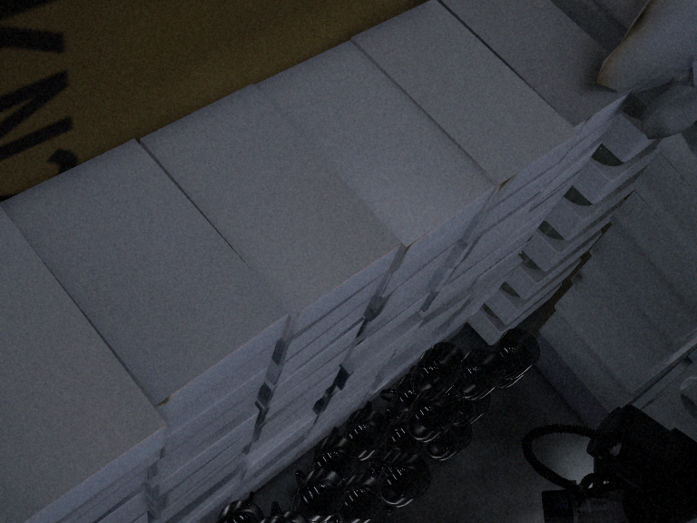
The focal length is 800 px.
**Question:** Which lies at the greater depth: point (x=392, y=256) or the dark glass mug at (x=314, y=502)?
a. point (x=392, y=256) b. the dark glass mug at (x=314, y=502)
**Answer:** b

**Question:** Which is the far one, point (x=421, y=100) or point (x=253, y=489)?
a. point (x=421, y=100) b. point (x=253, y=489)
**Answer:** b

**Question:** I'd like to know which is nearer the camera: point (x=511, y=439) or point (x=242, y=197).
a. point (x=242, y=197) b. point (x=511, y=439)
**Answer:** a

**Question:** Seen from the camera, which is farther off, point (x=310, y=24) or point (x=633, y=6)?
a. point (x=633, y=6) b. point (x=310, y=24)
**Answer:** a

